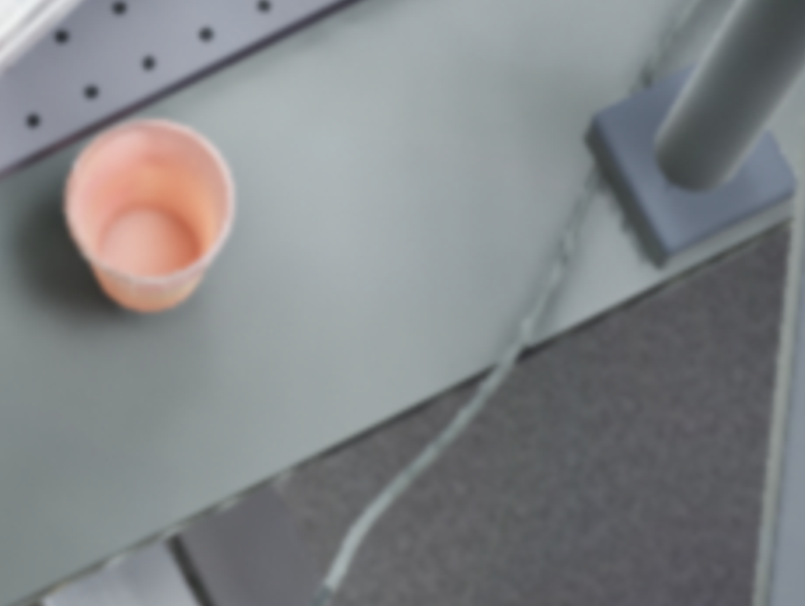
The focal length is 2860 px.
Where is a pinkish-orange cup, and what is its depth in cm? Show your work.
Position in the image: (169, 215)
Edge pixels: (91, 266), (213, 144)
Apparent size = √((213 − 91)² + (266 − 144)²) = 173 px
Real size ≈ 6.3 cm
Distance from the camera = focal length × real size / apparent size = 2860 × 6.3 / 173 = 104.2 cm
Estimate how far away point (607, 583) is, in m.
1.846
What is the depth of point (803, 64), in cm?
95.4
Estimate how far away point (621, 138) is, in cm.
110.0
